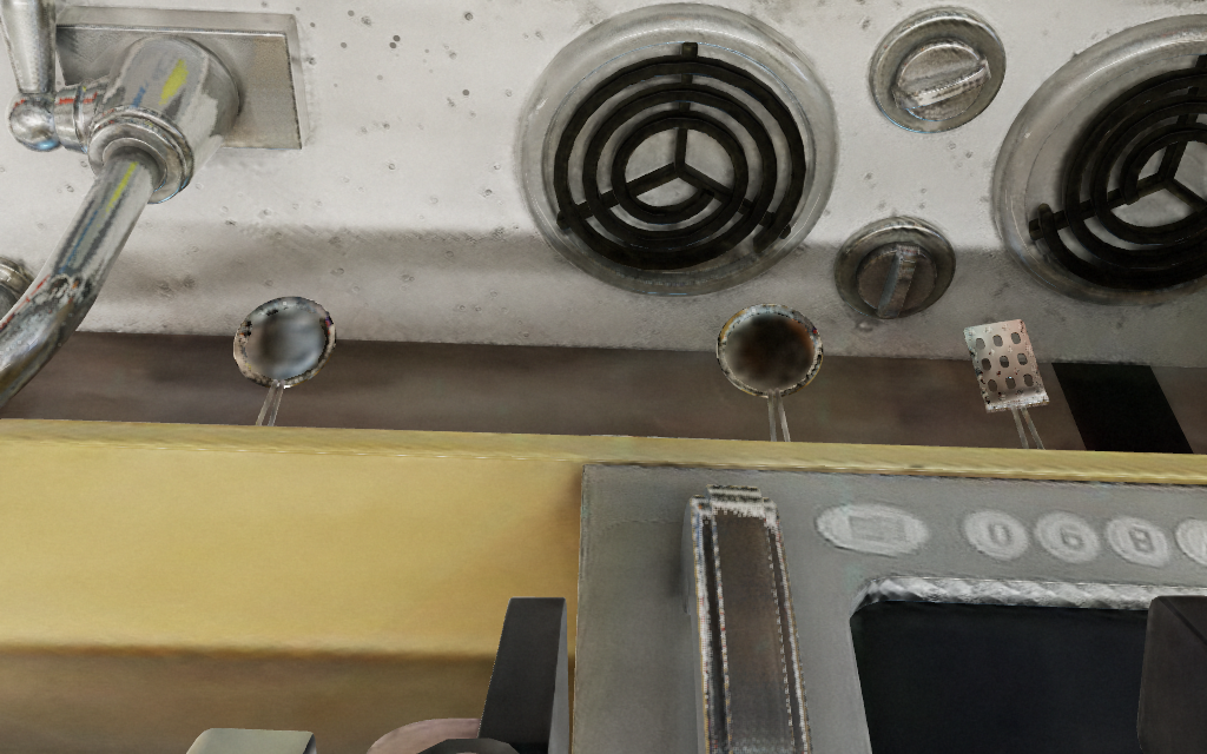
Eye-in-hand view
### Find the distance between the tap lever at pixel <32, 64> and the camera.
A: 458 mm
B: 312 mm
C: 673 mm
A: 458 mm

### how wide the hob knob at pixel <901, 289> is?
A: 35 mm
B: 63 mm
A: 35 mm

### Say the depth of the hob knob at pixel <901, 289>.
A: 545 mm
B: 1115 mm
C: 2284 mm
A: 545 mm

